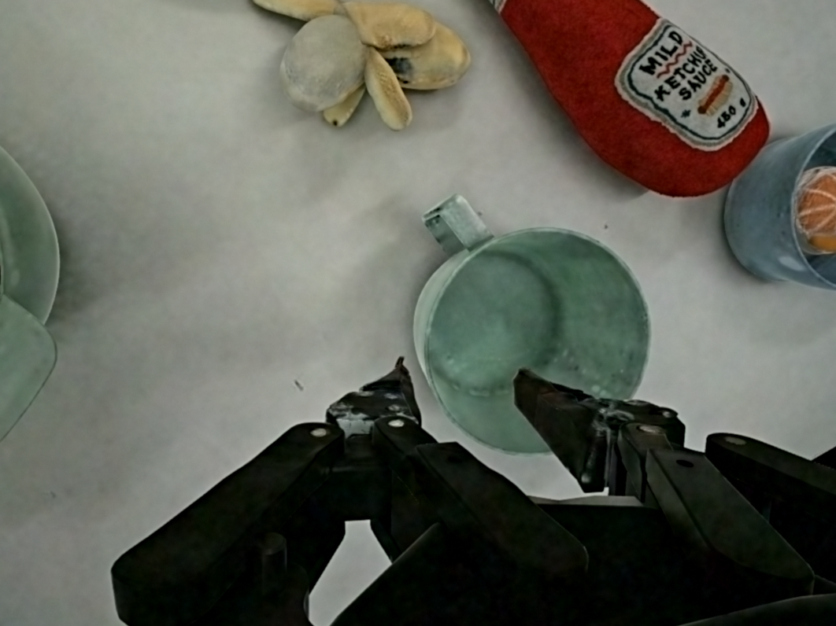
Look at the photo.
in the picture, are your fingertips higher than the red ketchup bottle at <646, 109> No.
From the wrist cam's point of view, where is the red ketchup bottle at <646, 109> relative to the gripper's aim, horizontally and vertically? Shift 0.12 metres right and 0.14 metres up.
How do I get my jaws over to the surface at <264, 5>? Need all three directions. Travel 0.11 metres left, 0.21 metres up and 0.11 metres forward.
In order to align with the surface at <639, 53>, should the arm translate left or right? I'm going with right.
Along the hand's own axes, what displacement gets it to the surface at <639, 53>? In the end effector's own frame, reaching the surface at <639, 53> takes a move of 0.11 metres right, 0.16 metres up and 0.07 metres forward.
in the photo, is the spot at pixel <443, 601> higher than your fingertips No.
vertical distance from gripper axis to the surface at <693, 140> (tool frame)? Should be 0.12 metres up.
